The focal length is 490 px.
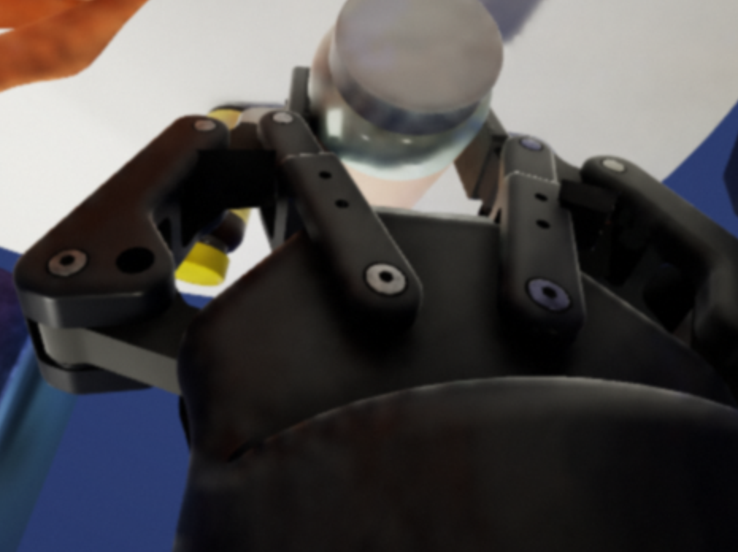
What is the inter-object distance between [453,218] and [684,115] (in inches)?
9.18

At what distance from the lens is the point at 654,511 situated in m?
0.040

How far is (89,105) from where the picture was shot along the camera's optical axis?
305mm

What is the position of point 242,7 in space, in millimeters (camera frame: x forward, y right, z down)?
(213, -67, -139)

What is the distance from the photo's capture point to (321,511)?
0.140 feet

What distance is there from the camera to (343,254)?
7.8 cm

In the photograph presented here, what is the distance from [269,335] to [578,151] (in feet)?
0.935

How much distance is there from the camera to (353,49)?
10.5 centimetres

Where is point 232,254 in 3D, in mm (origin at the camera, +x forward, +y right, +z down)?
(551, -166, -36)

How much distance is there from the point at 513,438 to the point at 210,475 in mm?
32

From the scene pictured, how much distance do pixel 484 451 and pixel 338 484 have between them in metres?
0.011

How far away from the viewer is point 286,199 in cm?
9.7

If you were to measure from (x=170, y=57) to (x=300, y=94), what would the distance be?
179 millimetres

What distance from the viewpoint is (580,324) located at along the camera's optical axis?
3.15 inches

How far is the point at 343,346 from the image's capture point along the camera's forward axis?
75 millimetres

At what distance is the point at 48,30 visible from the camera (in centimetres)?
11.0

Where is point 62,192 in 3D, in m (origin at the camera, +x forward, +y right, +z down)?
(0.450, -0.319, -0.090)

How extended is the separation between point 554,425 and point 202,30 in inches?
10.27
